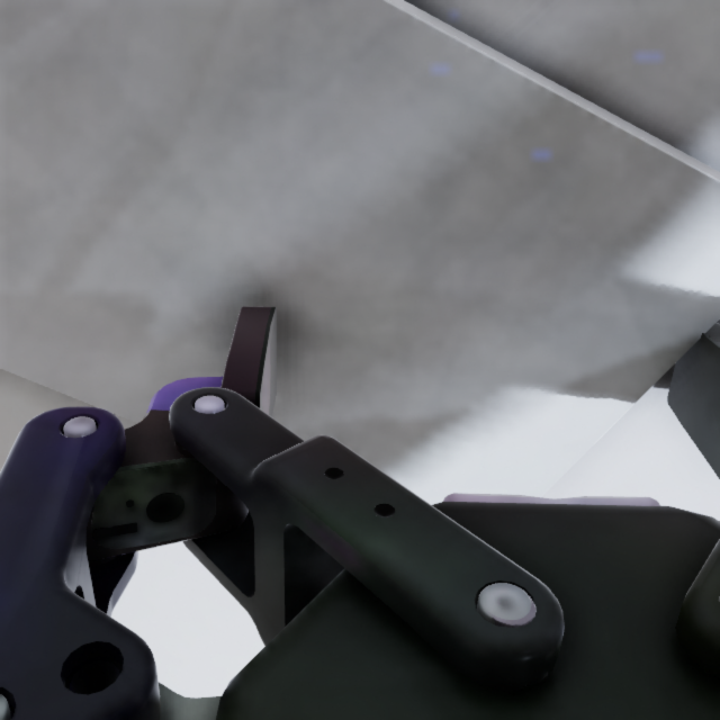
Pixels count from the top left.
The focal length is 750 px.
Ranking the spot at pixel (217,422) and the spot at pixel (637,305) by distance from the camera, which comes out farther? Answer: the spot at pixel (637,305)
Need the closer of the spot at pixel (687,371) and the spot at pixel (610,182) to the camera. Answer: the spot at pixel (610,182)
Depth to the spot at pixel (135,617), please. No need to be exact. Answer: 28 cm
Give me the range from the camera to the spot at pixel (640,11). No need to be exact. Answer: 12 cm
